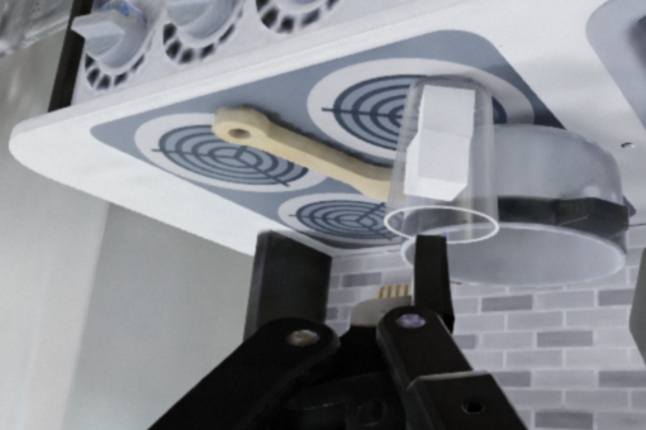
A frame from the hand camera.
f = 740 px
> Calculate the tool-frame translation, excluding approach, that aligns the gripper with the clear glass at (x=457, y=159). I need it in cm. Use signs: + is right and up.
-1.2, -2.2
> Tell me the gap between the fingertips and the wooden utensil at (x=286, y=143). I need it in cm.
26.4
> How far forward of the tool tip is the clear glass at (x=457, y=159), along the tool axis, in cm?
15.8
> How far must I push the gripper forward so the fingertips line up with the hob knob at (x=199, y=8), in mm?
251
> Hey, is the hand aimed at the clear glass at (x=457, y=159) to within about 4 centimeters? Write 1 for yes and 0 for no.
1
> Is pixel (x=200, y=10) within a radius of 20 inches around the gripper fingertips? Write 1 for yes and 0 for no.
1
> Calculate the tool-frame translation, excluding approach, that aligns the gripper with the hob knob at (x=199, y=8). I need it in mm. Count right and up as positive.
-146, 31
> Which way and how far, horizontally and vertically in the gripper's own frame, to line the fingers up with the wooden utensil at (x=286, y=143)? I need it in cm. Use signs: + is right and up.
-10.3, -3.9
